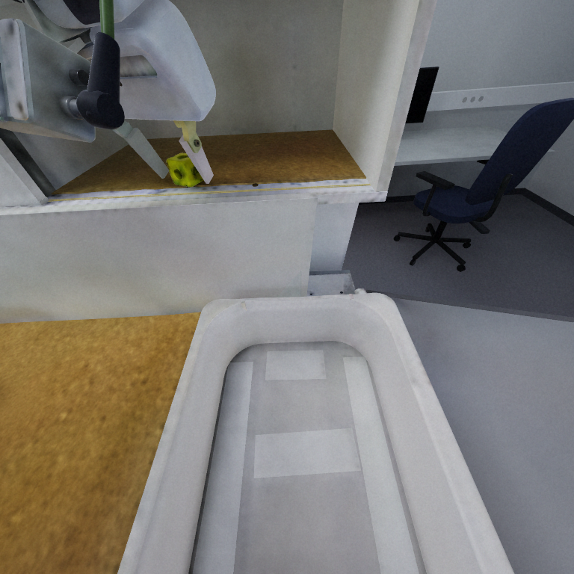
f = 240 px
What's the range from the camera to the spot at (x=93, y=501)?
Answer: 28.9 cm.
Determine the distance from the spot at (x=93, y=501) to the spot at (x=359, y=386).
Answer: 36.9 cm.
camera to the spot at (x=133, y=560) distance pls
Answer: 18.3 cm.
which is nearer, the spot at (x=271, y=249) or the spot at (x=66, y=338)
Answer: The spot at (x=271, y=249).
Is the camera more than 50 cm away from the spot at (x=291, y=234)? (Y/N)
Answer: N.
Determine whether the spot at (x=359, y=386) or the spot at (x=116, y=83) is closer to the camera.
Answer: The spot at (x=116, y=83).
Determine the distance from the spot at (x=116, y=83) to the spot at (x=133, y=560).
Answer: 33.1 cm.
